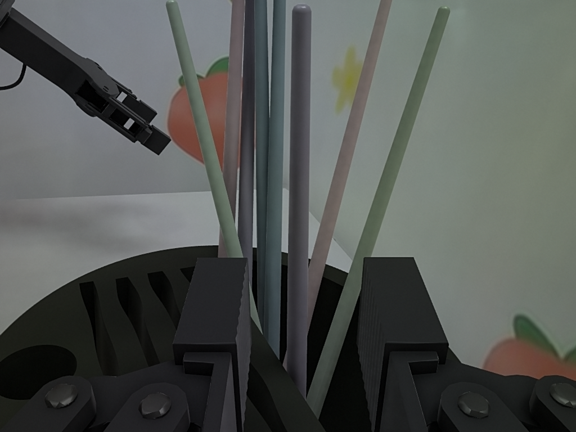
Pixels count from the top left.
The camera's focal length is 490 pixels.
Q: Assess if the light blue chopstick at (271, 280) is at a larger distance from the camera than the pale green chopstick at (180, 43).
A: Yes.
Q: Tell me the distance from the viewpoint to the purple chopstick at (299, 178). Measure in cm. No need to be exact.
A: Its depth is about 11 centimetres.
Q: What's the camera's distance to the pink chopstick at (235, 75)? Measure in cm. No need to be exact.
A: Somewhere near 16 centimetres.
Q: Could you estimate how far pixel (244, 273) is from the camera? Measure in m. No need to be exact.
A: About 0.07 metres from the camera.
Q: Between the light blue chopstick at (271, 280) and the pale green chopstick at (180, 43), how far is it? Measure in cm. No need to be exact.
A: Looks like 9 centimetres.
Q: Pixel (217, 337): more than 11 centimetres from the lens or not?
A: No.
